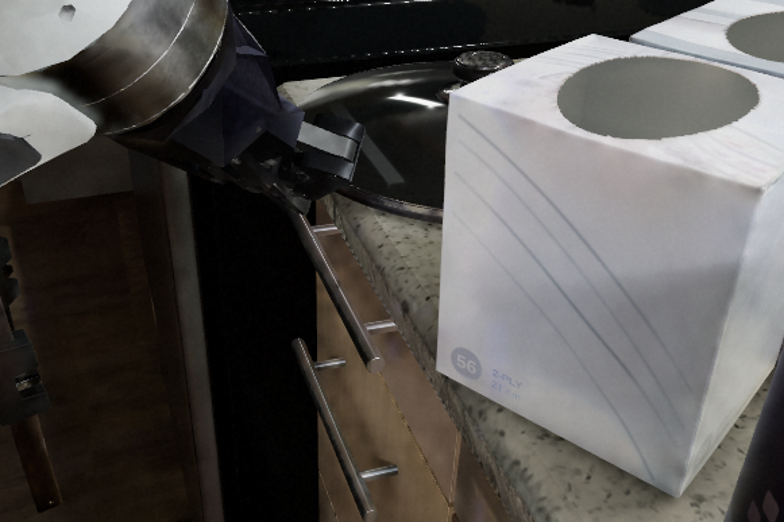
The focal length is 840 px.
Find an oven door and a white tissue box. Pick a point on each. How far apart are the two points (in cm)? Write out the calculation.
Oven door: pixel (201, 336), depth ≈ 78.1 cm
White tissue box: pixel (603, 273), depth ≈ 29.0 cm
Offset in the image plane ≈ 25.2 cm
Depth offset = 78.1 - 29.0 = 49.1 cm
Straight-line distance = sqrt(offset in the image plane^2 + depth offset^2) = sqrt(25.2^2 + 49.1^2) = 55.2 cm
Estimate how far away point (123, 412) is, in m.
1.602
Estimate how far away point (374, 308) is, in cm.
61.6
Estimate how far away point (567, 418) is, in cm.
33.1
